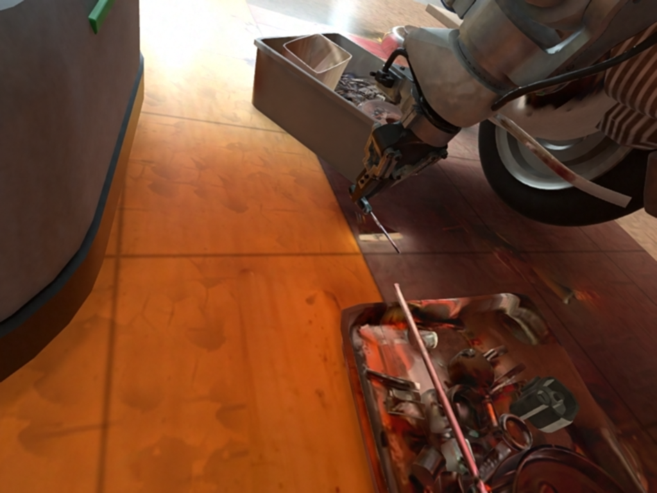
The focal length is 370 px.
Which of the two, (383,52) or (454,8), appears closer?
(454,8)

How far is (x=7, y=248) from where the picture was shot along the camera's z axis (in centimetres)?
18.8

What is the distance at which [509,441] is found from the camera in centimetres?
34.8

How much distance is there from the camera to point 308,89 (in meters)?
0.574

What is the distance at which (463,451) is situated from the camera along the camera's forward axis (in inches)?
12.21

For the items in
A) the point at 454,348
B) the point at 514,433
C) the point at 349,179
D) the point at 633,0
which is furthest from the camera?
the point at 349,179

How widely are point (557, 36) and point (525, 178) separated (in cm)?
42.7

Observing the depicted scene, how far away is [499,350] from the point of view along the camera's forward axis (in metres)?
0.428

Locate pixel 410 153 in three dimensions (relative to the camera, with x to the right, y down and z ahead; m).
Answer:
(0.085, -0.096, 0.380)

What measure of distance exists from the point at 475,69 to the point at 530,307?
0.325 meters

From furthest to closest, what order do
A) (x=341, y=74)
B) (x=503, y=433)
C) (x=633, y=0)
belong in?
(x=341, y=74) → (x=503, y=433) → (x=633, y=0)

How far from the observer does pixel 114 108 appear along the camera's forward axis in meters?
0.323

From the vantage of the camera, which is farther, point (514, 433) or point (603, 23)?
point (514, 433)

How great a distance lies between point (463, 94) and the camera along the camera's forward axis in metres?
0.293

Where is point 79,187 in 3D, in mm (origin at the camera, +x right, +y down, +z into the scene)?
(-161, -38, 239)

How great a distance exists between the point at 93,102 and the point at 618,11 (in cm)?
33.1

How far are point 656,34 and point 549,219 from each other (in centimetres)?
46.1

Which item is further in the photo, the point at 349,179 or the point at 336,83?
the point at 336,83

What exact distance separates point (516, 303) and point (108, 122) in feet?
1.628

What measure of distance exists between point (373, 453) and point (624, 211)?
533mm

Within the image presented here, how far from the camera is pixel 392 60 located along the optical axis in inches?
13.94

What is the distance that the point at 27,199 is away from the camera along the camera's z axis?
0.187 meters

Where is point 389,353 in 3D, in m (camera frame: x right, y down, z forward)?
(0.065, 0.114, 0.391)
